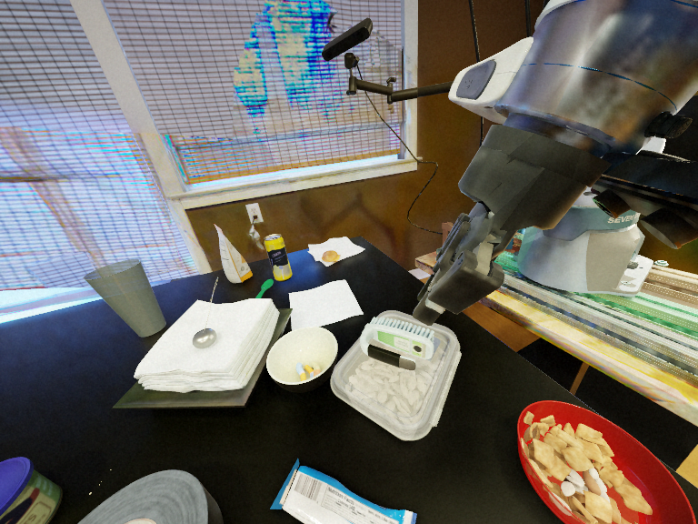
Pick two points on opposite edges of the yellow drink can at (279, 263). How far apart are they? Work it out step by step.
Physical span ≈ 14.9 cm
Edges: (271, 234), (285, 281)
Span in the image = √((285 − 271)² + (281 − 234)²) = 49 px
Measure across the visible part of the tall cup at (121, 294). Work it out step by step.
Physical span ≈ 18.1 cm
Edges: (109, 264), (139, 336)
Span in the image = √((139 − 109)² + (336 − 264)²) = 78 px
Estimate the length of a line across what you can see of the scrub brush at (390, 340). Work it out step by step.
Physical span ≈ 10.3 cm
Edges: (362, 332), (432, 354)
Span in the image = √((432 − 362)² + (354 − 332)²) = 73 px
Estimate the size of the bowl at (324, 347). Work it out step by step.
Physical span ≈ 11.3 cm
Edges: (278, 384), (330, 332)
Span in the image = √((330 − 278)² + (384 − 332)²) = 74 px
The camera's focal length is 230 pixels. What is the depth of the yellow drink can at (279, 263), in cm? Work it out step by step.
Depth = focal length × physical span / span in the image = 230 × 14.9 / 49 = 69.9 cm
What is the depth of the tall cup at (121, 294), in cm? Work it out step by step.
Depth = focal length × physical span / span in the image = 230 × 18.1 / 78 = 53.4 cm
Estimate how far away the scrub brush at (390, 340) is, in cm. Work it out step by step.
Depth = focal length × physical span / span in the image = 230 × 10.3 / 73 = 32.5 cm
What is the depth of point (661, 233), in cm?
12.5
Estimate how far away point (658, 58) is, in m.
0.10
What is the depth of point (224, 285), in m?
0.74
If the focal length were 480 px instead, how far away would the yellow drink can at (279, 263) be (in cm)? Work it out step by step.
Depth = focal length × physical span / span in the image = 480 × 14.9 / 49 = 146.0 cm
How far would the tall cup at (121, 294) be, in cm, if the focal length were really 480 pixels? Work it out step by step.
Depth = focal length × physical span / span in the image = 480 × 18.1 / 78 = 111.4 cm
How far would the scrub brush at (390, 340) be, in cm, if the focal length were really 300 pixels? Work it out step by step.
Depth = focal length × physical span / span in the image = 300 × 10.3 / 73 = 42.3 cm
